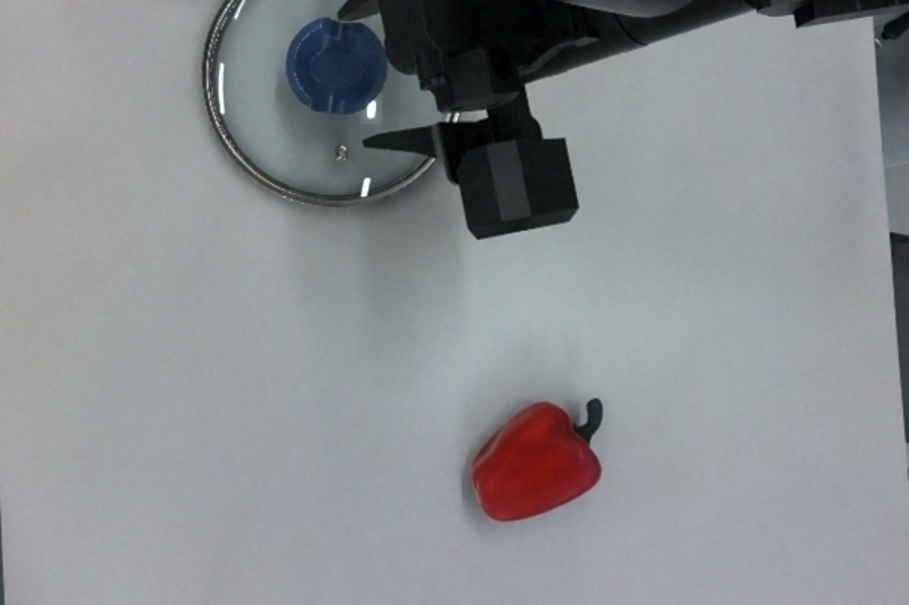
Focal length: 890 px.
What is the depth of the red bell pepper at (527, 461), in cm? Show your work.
Actual size ~ 7.8 cm
Opposite edges: (471, 480), (590, 441)
Size in pixels = sqrt((590 - 471)**2 + (480 - 441)**2) = 125 px
Distance from the camera = focal length * actual size / size in pixels = 890 * 7.8 / 125 = 55.5 cm
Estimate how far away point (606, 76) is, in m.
0.60
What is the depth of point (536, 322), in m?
0.59
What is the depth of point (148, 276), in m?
0.57
